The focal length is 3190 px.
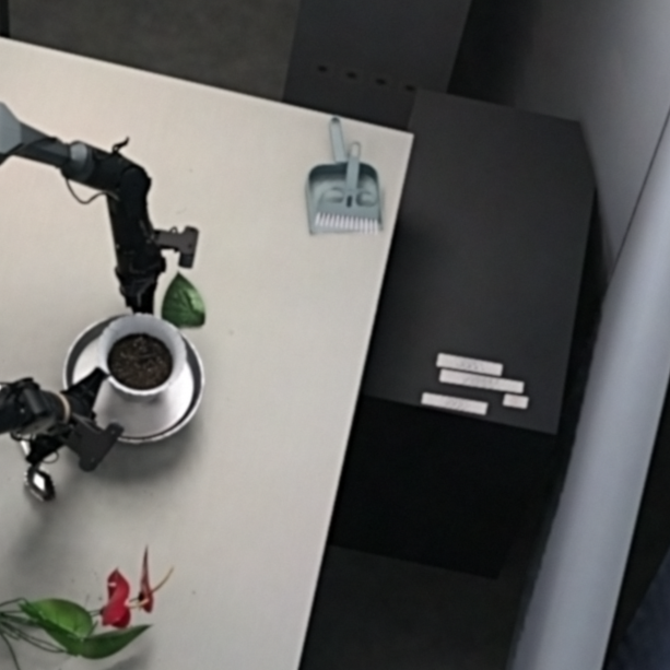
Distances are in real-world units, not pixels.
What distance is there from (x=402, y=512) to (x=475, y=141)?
24.02 inches

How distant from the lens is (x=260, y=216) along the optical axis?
4.701 meters

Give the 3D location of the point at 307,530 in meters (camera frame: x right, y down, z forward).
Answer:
(-0.038, 0.274, 4.484)

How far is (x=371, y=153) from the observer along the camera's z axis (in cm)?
477.1

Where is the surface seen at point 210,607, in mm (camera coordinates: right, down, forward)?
(-172, 376, 4415)

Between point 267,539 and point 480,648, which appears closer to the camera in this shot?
point 267,539

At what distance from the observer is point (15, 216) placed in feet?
15.275

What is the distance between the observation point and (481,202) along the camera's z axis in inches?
195.29

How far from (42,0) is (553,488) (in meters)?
1.347

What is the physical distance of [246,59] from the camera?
570.3 cm

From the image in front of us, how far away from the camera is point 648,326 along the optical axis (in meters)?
3.788

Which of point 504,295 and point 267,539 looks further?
point 504,295

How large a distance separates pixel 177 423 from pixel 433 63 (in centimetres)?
109.0

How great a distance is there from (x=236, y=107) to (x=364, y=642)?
97.1cm

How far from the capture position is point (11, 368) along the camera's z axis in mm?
4545

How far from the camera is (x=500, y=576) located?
17.405 feet

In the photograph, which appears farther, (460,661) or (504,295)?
(460,661)

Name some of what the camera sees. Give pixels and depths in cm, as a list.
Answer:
- red flower (62, 626): 428.1 cm
- white pot (159, 329): 446.1 cm
- dustpan (325, 173): 474.1 cm
- hand brush (349, 212): 470.9 cm
